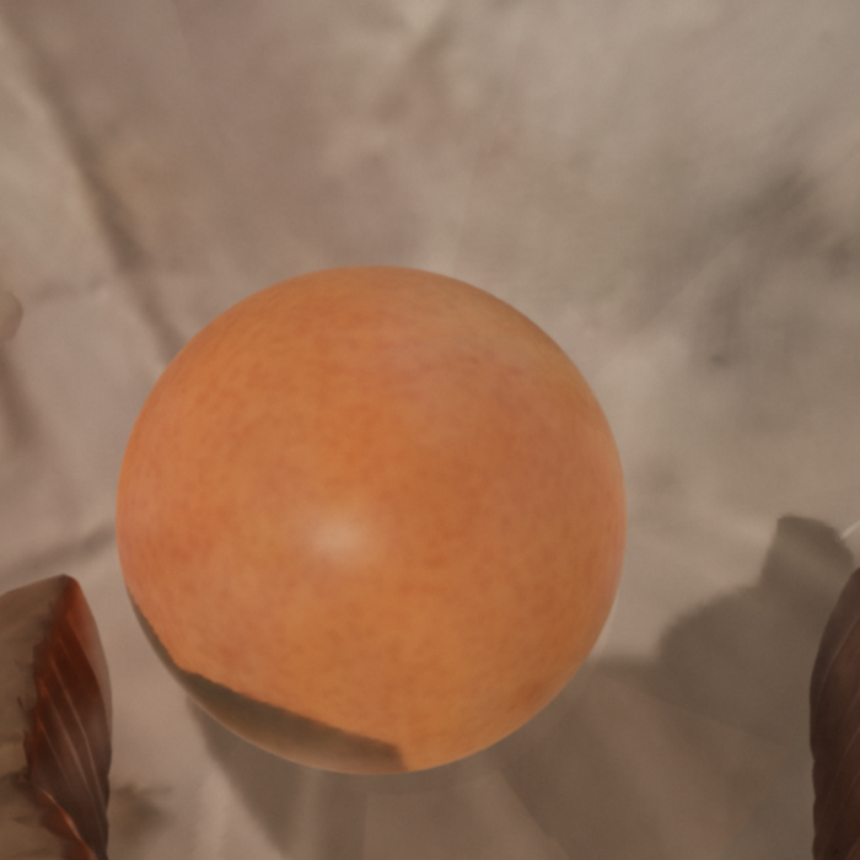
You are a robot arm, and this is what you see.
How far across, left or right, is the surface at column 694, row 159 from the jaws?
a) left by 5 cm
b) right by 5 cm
b)
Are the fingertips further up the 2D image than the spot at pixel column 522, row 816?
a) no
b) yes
b)
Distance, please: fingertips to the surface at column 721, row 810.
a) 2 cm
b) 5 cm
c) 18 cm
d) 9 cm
d)
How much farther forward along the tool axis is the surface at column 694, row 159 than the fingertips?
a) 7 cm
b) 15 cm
a)
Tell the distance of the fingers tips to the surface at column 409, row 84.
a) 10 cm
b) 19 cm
a)
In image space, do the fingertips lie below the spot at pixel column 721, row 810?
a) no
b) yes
a)
